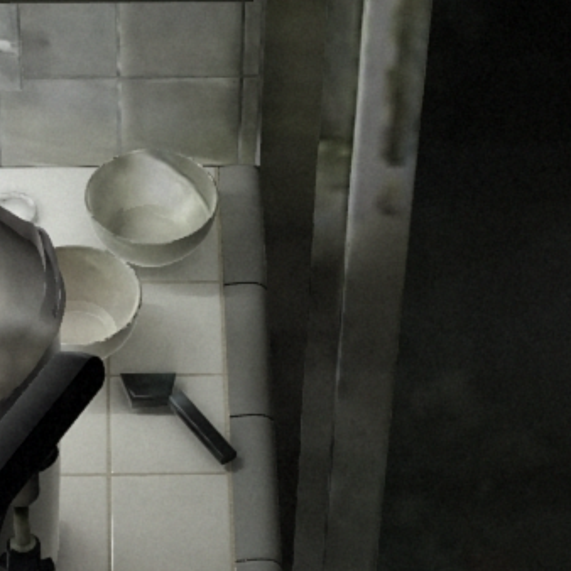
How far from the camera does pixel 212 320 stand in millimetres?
2461

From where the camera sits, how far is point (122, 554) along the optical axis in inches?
89.73

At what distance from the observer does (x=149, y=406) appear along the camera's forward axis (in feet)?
7.820

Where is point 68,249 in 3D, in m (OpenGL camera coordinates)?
(-0.193, 0.032, -2.437)

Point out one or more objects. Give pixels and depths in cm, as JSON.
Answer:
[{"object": "black scraper", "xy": [186, 411], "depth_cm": 237.0}, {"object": "larger white bowl", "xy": [159, 213], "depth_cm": 254.1}]

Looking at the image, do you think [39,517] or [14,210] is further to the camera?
[14,210]

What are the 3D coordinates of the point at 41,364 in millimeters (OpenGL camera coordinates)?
(-180, -58, -2017)

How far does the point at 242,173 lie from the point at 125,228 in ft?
0.434

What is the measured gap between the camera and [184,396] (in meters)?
2.382

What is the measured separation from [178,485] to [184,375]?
0.407 ft

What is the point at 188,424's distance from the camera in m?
2.365

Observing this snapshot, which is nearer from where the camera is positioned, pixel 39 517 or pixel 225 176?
pixel 39 517

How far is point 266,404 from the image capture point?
239.6 centimetres

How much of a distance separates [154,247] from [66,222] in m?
0.130

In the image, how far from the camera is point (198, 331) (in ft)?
8.042

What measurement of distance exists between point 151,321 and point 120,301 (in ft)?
0.117

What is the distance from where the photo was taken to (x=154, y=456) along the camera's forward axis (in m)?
2.352
